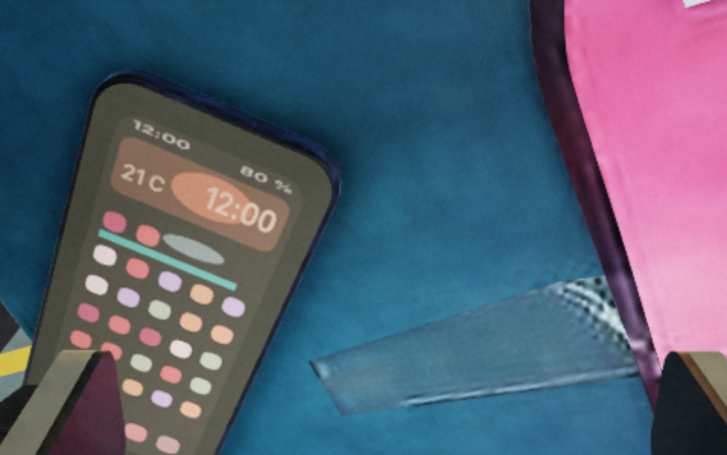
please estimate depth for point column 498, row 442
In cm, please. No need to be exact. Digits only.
31
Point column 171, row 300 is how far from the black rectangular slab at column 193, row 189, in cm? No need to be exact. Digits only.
5
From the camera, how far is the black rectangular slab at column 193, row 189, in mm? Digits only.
257
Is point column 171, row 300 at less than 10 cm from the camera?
no
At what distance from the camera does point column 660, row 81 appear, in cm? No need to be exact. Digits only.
23
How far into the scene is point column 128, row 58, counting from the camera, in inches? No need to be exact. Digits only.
10
